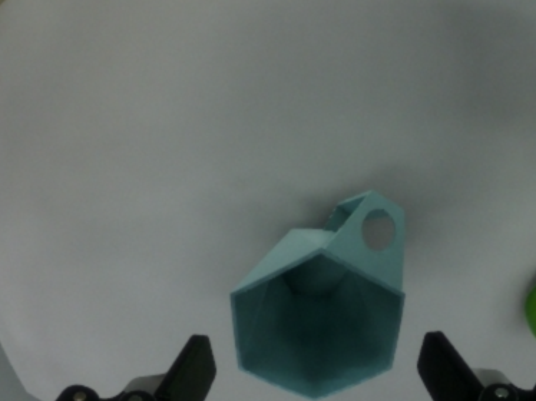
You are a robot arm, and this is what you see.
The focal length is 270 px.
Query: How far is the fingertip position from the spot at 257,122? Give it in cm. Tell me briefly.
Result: Estimated at 15.9 cm.
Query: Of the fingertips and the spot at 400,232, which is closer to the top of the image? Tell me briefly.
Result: The spot at 400,232 is closer to the top edge than the fingertips.
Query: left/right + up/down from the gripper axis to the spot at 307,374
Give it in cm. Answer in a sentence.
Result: Shift 0.4 cm to the left and 3.8 cm down.
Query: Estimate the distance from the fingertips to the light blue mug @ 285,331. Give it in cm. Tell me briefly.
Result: Around 5.9 cm, I'd say.
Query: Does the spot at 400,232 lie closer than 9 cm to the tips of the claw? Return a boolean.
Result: True
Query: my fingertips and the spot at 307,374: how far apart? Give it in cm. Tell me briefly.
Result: Looks like 4.2 cm.
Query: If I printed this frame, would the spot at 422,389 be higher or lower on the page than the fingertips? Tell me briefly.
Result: In the frame, the spot at 422,389 appears lower than the fingertips.
